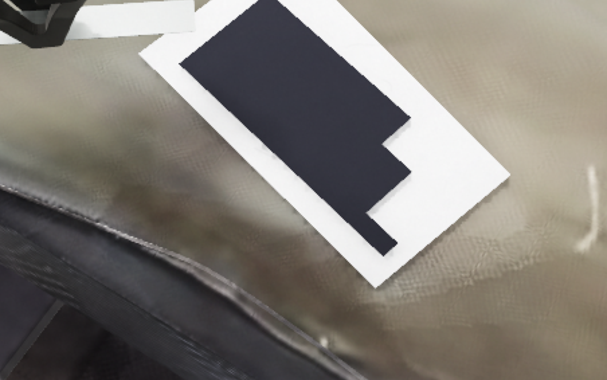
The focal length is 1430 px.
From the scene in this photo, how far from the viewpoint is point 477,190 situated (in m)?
0.634

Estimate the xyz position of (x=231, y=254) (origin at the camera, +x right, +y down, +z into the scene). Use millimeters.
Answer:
(-32, 28, 627)

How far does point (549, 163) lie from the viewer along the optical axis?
64.2 centimetres

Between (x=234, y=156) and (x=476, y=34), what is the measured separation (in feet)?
0.424

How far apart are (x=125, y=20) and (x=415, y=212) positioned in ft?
0.504

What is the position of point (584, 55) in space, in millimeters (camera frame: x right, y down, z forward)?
(131, -63, 666)

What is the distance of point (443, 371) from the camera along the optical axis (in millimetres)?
602

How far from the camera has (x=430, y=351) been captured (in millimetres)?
605

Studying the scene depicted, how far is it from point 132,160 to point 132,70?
47mm

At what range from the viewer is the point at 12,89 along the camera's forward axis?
26.02 inches

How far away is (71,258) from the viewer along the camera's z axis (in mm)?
641

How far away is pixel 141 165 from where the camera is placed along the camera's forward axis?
0.643 meters

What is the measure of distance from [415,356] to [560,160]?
114 mm

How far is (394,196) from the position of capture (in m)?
0.633

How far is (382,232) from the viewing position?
2.047 ft

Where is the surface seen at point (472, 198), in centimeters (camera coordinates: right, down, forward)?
(7.5, 0.4, 63.3)
